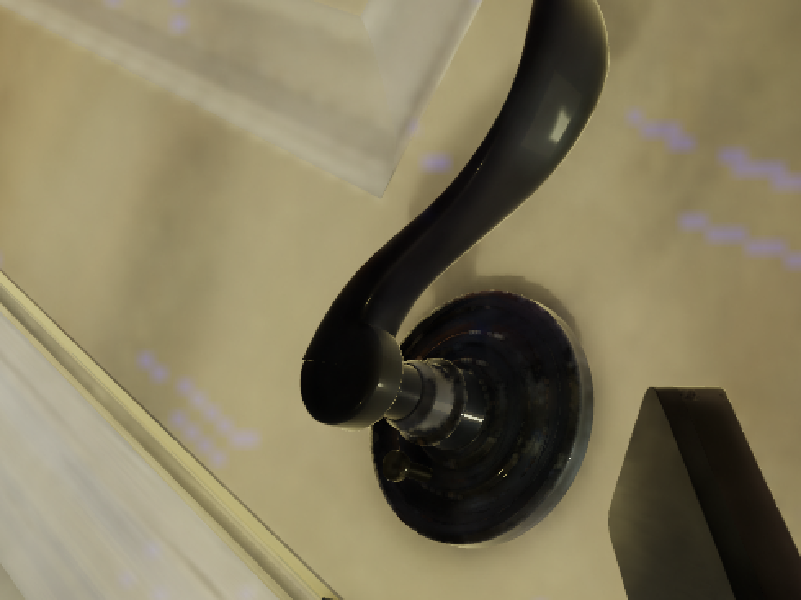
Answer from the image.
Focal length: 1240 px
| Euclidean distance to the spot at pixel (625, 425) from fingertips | 0.175 m |
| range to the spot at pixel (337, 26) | 0.408 m |
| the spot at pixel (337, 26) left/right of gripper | right |
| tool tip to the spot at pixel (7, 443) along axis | 0.238 m |
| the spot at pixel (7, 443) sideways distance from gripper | left by 0.088 m |
